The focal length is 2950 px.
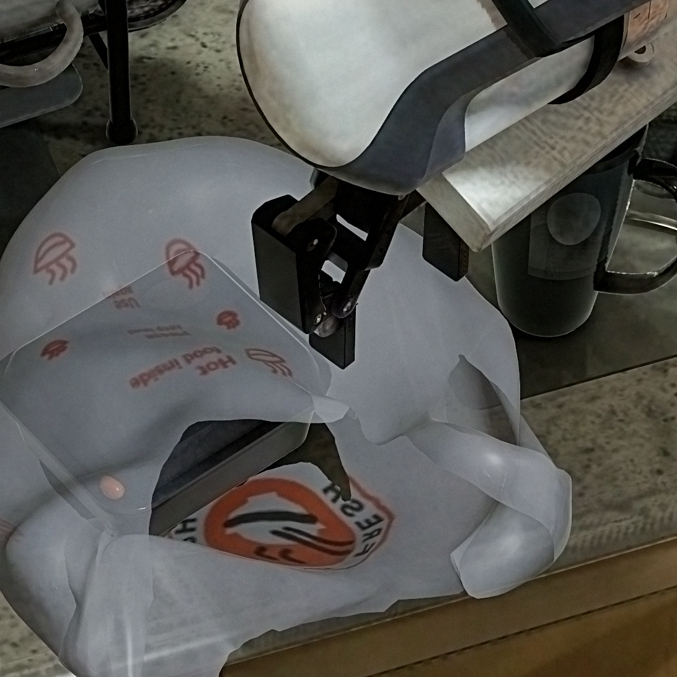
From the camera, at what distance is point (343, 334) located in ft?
4.079

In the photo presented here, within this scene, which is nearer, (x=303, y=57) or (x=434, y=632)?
(x=303, y=57)

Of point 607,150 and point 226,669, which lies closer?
point 607,150

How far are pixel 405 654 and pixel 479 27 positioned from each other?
0.640m

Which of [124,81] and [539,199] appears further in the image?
[124,81]

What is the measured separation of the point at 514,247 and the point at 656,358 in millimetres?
120

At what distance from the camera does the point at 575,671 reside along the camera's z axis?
1.563 metres

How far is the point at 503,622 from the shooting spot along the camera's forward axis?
150.2 centimetres

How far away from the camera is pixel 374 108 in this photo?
3.134 feet

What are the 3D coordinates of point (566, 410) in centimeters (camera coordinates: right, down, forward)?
(11.4, 3.6, 147.6)

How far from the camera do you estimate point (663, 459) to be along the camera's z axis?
145.6cm

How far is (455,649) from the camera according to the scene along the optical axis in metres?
1.505

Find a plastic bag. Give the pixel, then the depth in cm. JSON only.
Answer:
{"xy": [97, 406], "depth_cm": 133.9}

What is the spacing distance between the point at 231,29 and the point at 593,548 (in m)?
0.398

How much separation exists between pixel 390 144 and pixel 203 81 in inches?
26.41

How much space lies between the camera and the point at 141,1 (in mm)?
1662

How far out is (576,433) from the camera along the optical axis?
4.811 ft

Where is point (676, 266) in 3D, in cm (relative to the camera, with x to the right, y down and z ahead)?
(18.7, -4.0, 162.7)
